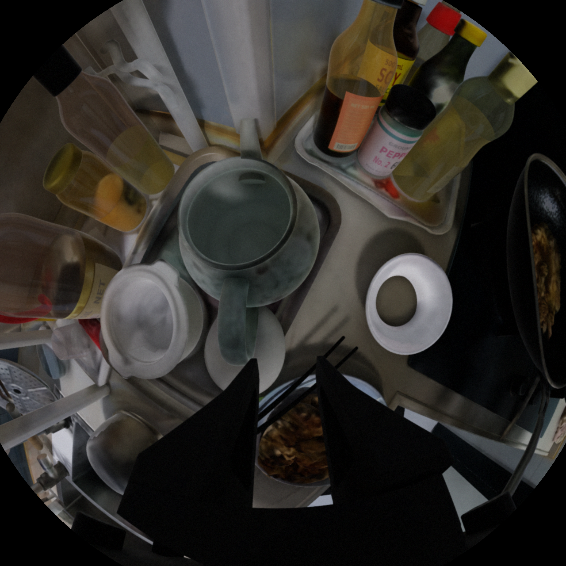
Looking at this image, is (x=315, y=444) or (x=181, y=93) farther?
(x=315, y=444)

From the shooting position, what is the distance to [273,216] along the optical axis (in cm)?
25.3

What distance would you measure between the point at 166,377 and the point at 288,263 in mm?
224

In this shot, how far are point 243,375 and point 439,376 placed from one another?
308mm

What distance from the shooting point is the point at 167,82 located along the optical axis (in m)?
0.127

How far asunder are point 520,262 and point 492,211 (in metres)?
0.198

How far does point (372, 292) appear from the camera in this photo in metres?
0.247

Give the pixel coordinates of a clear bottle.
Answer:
(455,129)

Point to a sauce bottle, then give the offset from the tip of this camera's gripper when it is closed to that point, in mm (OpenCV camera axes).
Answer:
(349,108), offset (66, -221, 66)

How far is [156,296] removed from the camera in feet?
0.807

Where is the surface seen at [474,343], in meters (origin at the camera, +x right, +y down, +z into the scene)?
(0.300, 0.095, 0.252)

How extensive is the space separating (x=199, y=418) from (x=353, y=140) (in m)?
0.297

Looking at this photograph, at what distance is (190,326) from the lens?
0.656 ft

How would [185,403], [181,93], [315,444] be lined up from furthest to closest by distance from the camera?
1. [185,403]
2. [315,444]
3. [181,93]

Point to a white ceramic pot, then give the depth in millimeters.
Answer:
(147, 329), 241 millimeters

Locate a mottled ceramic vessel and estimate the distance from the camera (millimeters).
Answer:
(236,242), 257 millimeters

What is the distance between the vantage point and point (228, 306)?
0.144m

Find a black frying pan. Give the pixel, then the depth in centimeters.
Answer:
[518, 268], 14.0 centimeters

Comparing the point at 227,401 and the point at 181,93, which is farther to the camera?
the point at 181,93

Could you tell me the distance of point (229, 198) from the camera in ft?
0.788

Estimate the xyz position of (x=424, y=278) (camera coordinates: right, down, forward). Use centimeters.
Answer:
(17.7, -0.6, 24.1)

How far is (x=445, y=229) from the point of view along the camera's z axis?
254 mm
